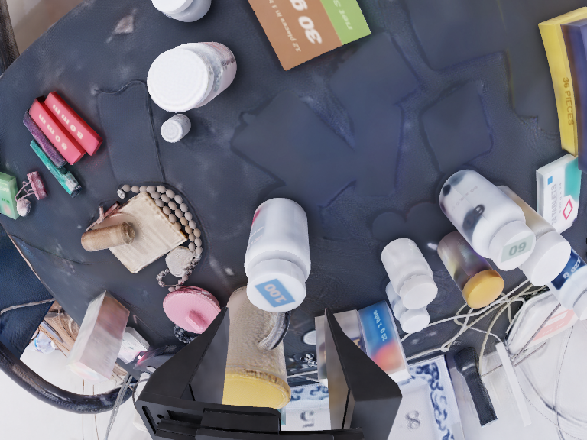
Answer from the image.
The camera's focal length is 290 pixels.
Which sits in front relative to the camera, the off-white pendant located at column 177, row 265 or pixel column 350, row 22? pixel column 350, row 22
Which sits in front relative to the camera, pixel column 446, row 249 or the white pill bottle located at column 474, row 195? the white pill bottle located at column 474, row 195
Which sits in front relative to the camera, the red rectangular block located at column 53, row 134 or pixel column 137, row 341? the red rectangular block located at column 53, row 134
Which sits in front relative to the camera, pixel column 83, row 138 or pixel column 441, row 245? pixel column 83, row 138
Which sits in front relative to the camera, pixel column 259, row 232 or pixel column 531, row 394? pixel column 259, row 232
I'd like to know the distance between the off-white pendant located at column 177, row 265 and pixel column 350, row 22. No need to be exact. roughly 0.28 m
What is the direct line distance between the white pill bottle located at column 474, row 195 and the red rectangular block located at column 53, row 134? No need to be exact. roughly 0.38 m
